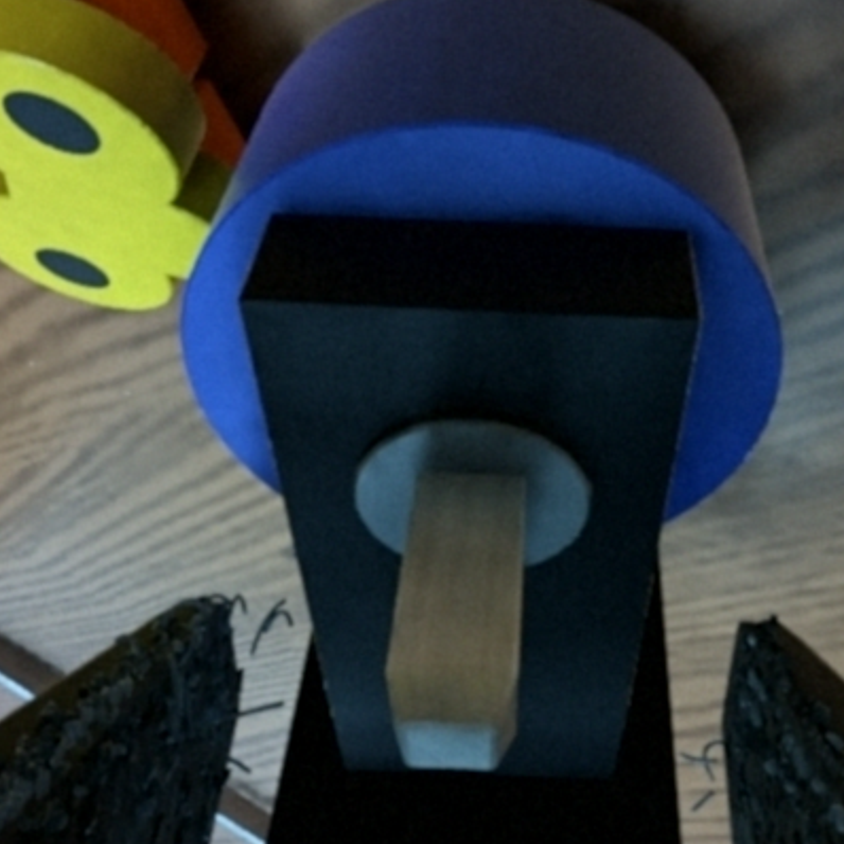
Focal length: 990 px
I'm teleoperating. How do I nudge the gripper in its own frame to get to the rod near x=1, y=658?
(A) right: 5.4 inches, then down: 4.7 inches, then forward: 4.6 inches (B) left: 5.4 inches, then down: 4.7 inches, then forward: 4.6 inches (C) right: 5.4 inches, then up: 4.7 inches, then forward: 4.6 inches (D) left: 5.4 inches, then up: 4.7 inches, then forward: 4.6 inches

(B)

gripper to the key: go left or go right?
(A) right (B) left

(B)

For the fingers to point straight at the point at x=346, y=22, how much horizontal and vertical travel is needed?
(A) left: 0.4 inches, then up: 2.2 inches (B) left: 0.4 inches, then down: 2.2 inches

(A)

